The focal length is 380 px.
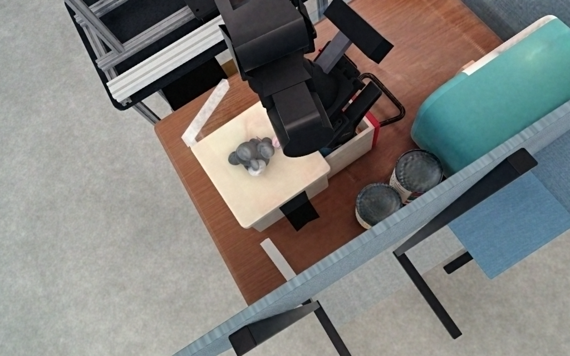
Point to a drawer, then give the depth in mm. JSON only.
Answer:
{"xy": [337, 162], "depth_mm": 580}

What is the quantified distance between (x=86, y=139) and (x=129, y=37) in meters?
0.86

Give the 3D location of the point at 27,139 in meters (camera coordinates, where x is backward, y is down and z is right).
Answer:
(-1.563, -0.157, -1.058)

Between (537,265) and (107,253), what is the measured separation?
4.652 feet

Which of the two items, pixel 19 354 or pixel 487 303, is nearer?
pixel 487 303

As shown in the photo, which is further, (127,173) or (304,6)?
(127,173)

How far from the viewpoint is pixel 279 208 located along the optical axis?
0.56 metres

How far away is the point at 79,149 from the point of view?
1.51 metres

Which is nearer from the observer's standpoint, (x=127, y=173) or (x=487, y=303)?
(x=487, y=303)

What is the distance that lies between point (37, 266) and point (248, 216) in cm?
125.3

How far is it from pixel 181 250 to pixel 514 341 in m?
1.07

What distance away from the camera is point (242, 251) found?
0.62 meters

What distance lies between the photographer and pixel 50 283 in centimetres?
136.9

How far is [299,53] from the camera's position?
15.06 inches

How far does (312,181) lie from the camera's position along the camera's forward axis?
20.67 inches

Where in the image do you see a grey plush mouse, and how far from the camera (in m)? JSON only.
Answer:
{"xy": [246, 151], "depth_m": 0.505}

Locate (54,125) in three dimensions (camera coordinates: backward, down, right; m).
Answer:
(-1.563, -0.216, -0.948)

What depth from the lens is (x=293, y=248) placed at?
60.5cm

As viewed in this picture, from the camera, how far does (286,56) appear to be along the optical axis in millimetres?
381
